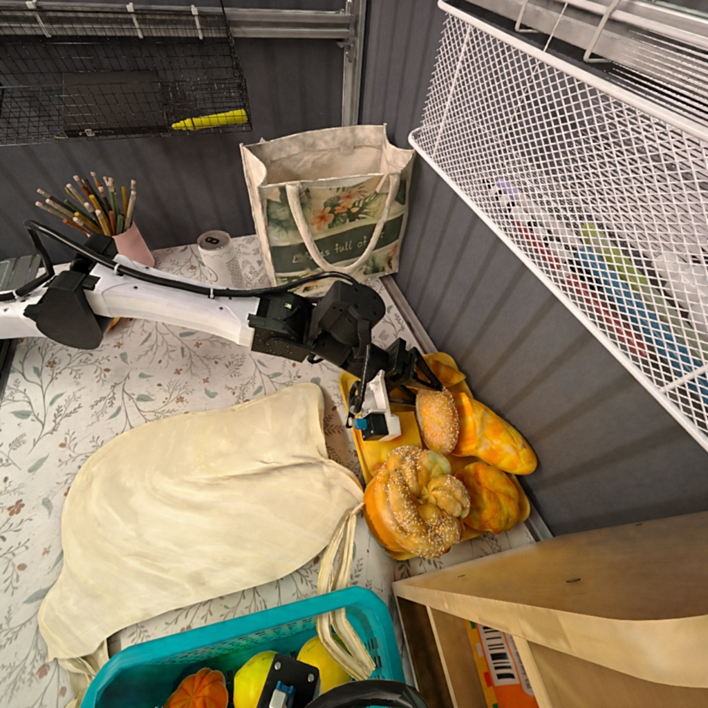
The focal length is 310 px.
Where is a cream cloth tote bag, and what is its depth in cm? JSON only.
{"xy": [321, 222], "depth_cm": 55.7}
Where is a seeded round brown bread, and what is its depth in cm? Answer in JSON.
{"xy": [410, 487], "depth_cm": 36.8}
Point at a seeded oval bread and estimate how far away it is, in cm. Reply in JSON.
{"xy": [444, 429], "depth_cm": 44.6}
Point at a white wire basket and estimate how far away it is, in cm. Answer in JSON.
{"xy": [648, 107], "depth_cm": 14.5}
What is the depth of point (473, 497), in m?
0.421
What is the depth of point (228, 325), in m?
0.385
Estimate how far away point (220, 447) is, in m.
0.453
